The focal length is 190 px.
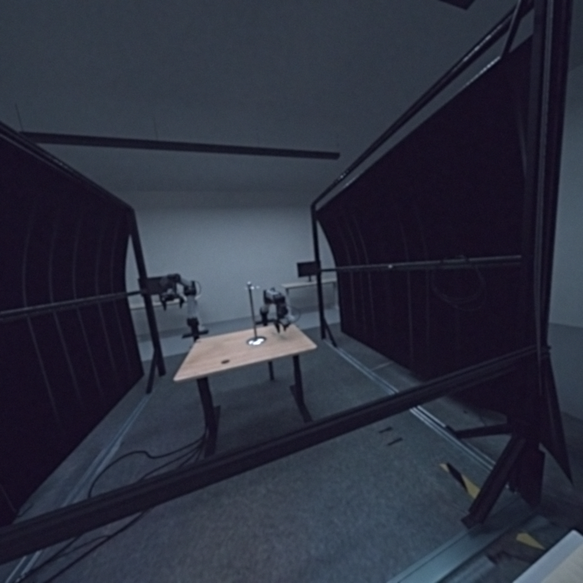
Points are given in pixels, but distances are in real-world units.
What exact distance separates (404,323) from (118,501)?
77.60 inches

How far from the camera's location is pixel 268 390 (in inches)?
67.60

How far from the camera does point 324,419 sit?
46.6 centimetres

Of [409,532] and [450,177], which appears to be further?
[450,177]

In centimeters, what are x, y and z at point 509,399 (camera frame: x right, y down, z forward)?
(123.4, 61.2, 105.1)

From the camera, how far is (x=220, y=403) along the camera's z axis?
5.307ft

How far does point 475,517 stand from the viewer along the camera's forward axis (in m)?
0.73

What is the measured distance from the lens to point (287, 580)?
2.174 feet

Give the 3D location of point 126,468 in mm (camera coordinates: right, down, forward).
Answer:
(-1006, 1079, 1127)

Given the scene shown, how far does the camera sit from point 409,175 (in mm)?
1288

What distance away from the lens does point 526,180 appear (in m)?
0.68

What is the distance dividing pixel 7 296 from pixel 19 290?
5.9 cm

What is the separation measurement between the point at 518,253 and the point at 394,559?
1443 mm

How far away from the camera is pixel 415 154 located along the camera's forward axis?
119.5cm

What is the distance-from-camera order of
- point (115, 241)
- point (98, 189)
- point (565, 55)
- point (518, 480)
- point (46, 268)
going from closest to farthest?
1. point (565, 55)
2. point (518, 480)
3. point (46, 268)
4. point (98, 189)
5. point (115, 241)

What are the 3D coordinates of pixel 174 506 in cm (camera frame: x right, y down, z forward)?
(-57.6, 106.0, 91.2)

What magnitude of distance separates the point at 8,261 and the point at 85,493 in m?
1.37

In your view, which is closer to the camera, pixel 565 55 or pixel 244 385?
pixel 565 55

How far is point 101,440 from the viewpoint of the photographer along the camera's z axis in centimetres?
135.7

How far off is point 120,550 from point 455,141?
249.9cm

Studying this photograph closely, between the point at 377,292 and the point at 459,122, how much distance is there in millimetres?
1393

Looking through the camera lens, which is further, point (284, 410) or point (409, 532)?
point (284, 410)

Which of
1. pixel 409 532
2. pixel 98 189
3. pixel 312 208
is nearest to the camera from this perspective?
pixel 409 532
